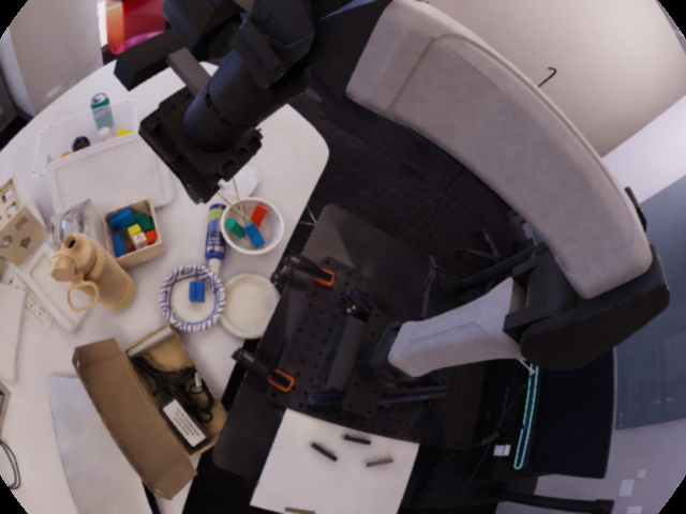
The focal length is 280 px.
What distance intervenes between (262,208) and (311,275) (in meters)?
0.23

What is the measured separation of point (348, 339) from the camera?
1.631 feet

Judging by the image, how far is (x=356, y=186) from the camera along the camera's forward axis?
193.3 centimetres

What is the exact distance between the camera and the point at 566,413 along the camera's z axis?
39.9cm

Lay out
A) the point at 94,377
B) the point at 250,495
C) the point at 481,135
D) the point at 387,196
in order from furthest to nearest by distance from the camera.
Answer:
the point at 387,196 → the point at 250,495 → the point at 94,377 → the point at 481,135

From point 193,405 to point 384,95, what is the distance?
2.028 ft

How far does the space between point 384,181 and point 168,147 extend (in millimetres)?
1990

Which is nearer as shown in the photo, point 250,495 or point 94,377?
point 94,377

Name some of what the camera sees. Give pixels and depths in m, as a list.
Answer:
- patterned paper plate (202, 314): 0.565 m
- white rectangular sheet (301, 449): 0.404 m
- cardboard box (166, 460): 0.350 m

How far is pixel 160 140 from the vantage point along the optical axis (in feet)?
0.64

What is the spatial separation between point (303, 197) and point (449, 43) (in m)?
0.74

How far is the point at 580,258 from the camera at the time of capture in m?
0.11

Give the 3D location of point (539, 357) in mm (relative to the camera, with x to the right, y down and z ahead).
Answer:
(147, 75, 165)

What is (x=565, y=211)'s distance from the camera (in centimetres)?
10.7

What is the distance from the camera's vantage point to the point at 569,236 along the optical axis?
0.11 m

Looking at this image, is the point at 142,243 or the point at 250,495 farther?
the point at 250,495

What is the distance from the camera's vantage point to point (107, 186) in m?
0.50

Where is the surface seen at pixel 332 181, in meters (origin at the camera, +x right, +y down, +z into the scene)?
(-0.069, -0.515, 1.864)
